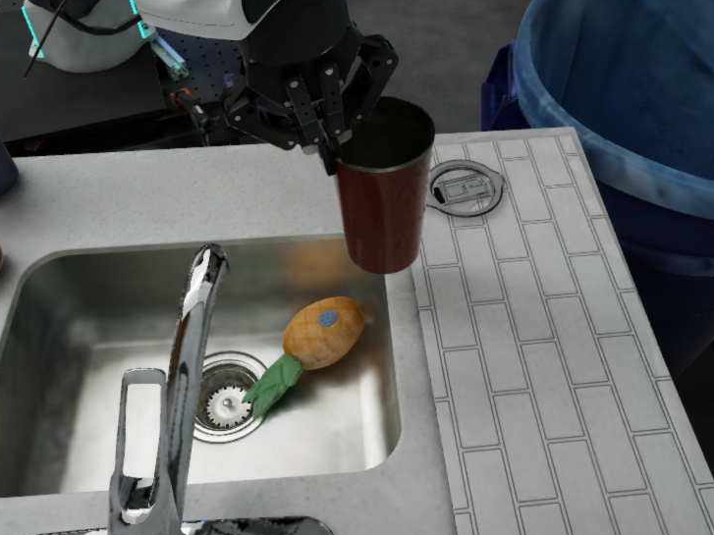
**Measure how far the dark red tumbler near (395, 198) and the spot at pixel (262, 207) are from each other.
[A] 39 cm
[B] 26 cm**
[B]

**For this photo, is the chrome faucet near (132, 530) or the dark red tumbler near (395, 198) closer to the camera?
[A] the chrome faucet
[B] the dark red tumbler**
[A]

**Estimate the real-world distance between the spot at pixel (701, 32) and the chrome faucet near (132, 530).
[A] 233 cm
[B] 120 cm**
[B]

**Determine whether the spot at pixel (499, 418) or the spot at pixel (354, 93) is closer to the camera.
[A] the spot at pixel (499, 418)
[B] the spot at pixel (354, 93)**
[B]

**Nearer to camera: the spot at pixel (505, 444), or the spot at pixel (701, 32)?
[A] the spot at pixel (701, 32)
[B] the spot at pixel (505, 444)**
[B]

**For the spot at pixel (167, 330) and the spot at pixel (699, 372), which is farther from the camera?
[A] the spot at pixel (167, 330)
[B] the spot at pixel (699, 372)**
[B]

